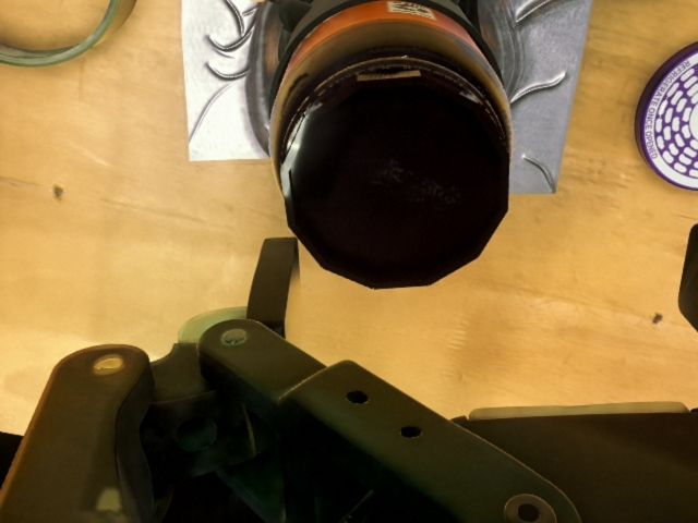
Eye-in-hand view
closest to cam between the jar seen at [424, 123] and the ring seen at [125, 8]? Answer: The jar.
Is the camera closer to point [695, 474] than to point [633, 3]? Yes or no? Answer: Yes.
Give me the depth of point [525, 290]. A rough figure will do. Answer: Approx. 14 inches.
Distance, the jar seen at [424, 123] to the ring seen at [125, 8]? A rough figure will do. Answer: Approx. 6 inches.
